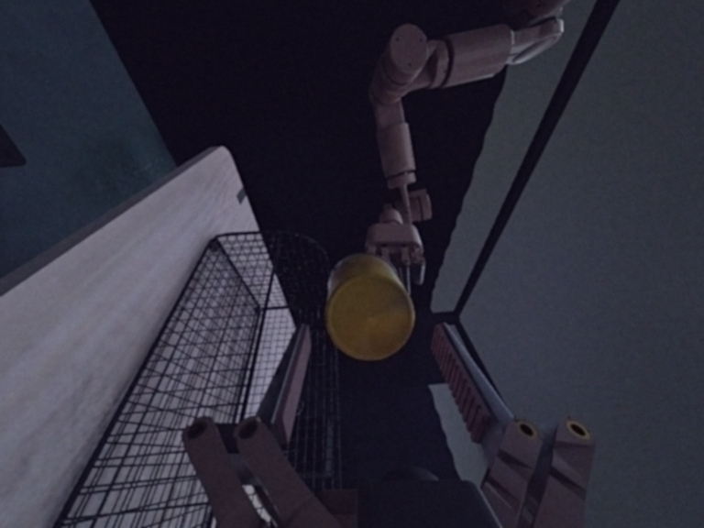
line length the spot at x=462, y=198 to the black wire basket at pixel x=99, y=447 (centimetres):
163.8
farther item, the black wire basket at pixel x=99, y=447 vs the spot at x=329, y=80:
spot at x=329, y=80
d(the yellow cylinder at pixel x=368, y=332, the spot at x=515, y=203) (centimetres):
126.2
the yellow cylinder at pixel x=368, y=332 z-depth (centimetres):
14.6
